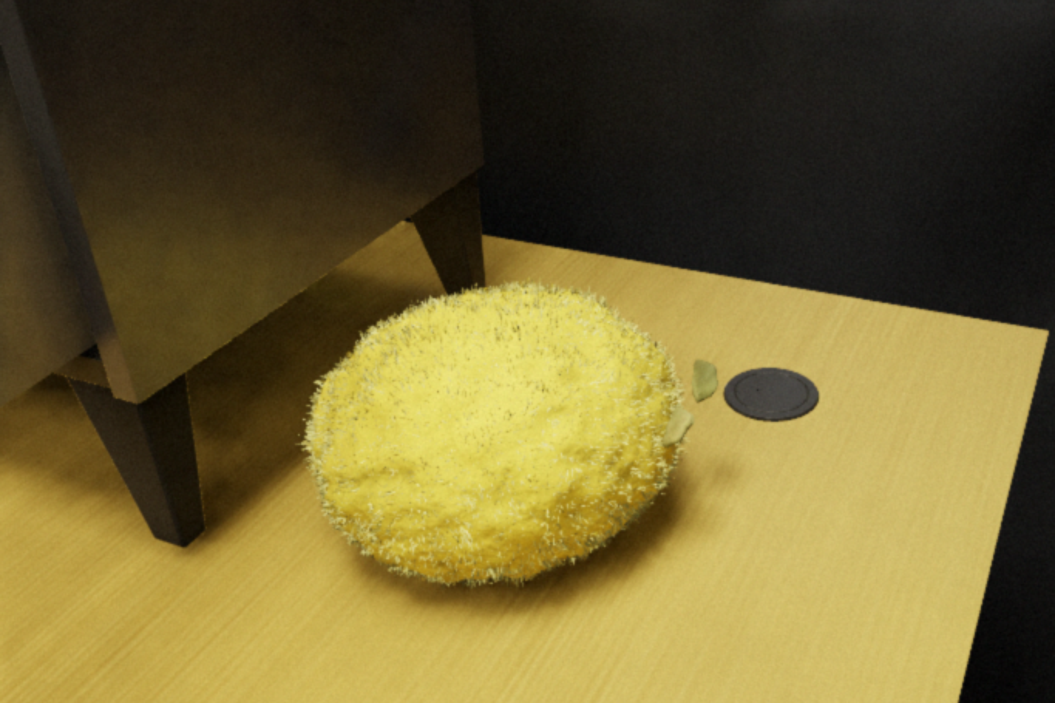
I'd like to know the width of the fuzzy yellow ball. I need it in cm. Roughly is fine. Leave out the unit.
17

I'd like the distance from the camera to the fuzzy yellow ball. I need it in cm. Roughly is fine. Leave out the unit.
45

